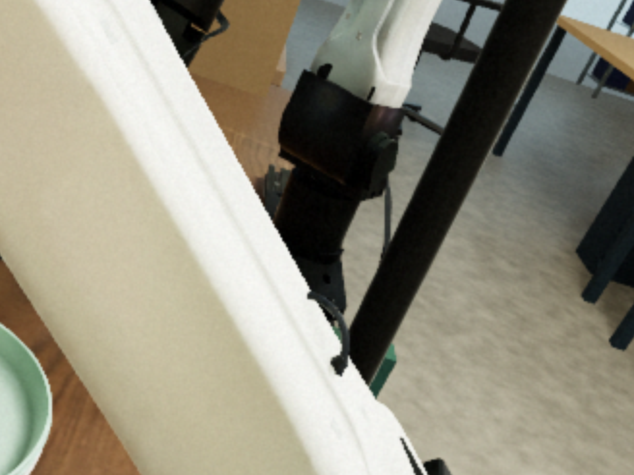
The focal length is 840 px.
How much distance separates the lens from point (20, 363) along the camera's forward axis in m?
0.45

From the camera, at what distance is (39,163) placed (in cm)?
17.3

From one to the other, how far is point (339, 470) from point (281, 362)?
2.9 cm

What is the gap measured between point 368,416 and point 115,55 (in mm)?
109

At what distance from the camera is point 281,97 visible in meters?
1.24

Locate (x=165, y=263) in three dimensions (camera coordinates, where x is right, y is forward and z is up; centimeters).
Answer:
(-3.3, 17.9, -0.6)

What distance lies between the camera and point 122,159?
0.17m

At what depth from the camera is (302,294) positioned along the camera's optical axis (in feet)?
0.68

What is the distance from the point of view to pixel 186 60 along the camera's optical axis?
1.418 feet

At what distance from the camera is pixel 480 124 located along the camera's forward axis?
42.8 cm

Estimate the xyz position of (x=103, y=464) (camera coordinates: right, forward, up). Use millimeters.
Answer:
(-118, 449, -127)

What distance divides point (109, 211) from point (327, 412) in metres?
0.07

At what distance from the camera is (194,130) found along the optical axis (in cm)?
18.6

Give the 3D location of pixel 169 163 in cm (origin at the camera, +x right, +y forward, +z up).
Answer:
(-3.1, 17.5, 1.6)

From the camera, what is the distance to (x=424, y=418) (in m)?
2.05
